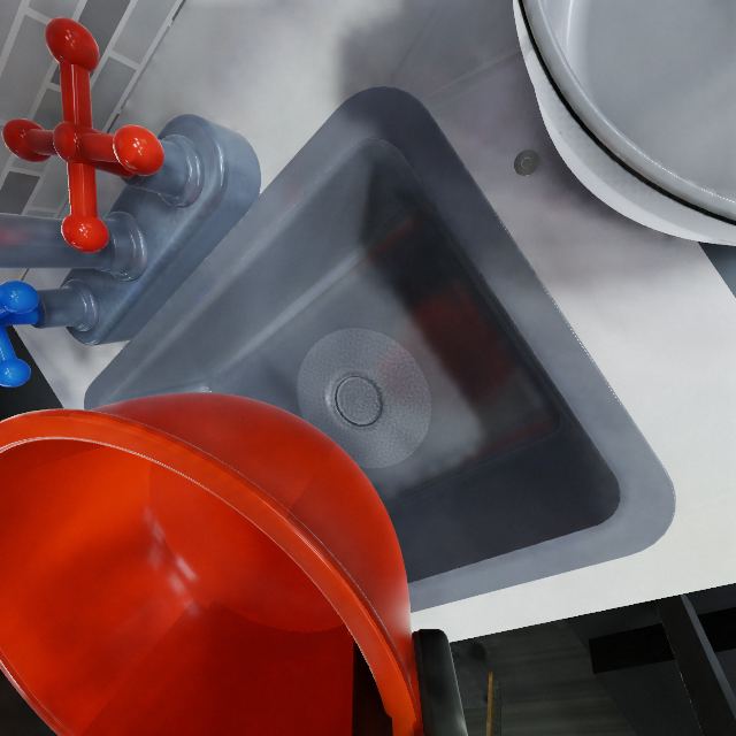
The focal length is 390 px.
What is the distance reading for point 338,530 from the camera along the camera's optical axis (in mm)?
69

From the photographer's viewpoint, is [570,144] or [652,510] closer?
[570,144]

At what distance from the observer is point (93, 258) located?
148 mm

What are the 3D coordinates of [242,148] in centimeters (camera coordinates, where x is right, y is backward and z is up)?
(-4.8, -14.8, 8.4)

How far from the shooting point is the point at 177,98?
0.164 metres

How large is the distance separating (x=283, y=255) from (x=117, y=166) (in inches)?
2.90

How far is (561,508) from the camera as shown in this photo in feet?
0.502

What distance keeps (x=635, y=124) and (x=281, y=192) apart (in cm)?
11.7

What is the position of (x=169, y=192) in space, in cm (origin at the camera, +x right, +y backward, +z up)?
(-7.2, -14.0, 6.3)

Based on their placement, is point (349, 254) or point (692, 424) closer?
point (692, 424)

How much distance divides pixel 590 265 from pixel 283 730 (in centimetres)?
16.4

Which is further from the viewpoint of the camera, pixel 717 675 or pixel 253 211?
pixel 717 675

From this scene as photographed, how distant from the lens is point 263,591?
0.450 ft

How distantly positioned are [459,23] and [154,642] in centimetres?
21.7

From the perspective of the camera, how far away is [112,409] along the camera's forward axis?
75 mm

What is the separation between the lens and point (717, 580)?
126 millimetres

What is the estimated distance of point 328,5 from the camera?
132mm
